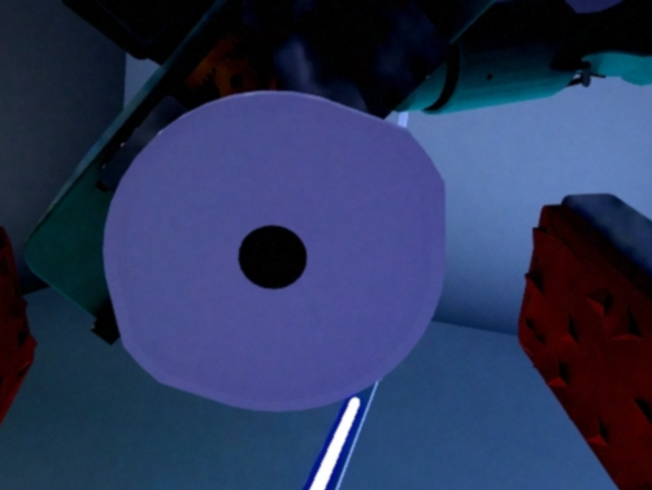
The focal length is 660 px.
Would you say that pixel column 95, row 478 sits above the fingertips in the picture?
no
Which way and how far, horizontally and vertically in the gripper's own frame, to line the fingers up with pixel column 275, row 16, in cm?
right: 0.2cm, then up: 1.9cm
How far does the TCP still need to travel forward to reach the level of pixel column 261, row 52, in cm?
9.4cm
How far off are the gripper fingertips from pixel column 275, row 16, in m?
0.083m
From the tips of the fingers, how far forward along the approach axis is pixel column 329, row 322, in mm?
9mm
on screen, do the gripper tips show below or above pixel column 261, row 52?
below
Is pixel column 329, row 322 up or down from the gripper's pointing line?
down
